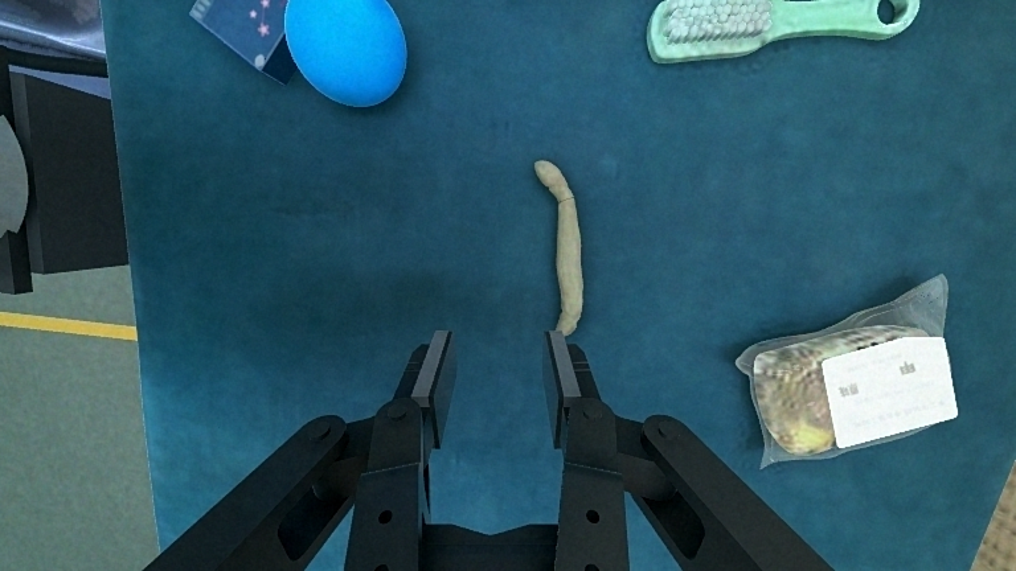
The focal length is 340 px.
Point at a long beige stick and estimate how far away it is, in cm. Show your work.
Pixel: (568, 225)
Endpoints: (569, 334), (571, 198)
Apparent size = sqrt((571 - 569)^2 + (334 - 198)^2) = 136 px
Actual size: about 9.6 cm
Depth = focal length * actual size / apparent size = 340 * 9.6 / 136 = 24.0 cm
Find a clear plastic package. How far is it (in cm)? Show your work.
Pixel: (843, 399)
Endpoints: (834, 325), (879, 443)
Apparent size = sqrt((879 - 834)^2 + (443 - 325)^2) = 126 px
Actual size: about 8.5 cm
Depth = focal length * actual size / apparent size = 340 * 8.5 / 126 = 22.9 cm
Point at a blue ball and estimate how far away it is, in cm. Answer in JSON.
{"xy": [335, 42], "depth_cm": 17.1}
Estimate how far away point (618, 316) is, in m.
0.258
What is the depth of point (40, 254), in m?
0.256
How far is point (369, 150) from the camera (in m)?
0.238
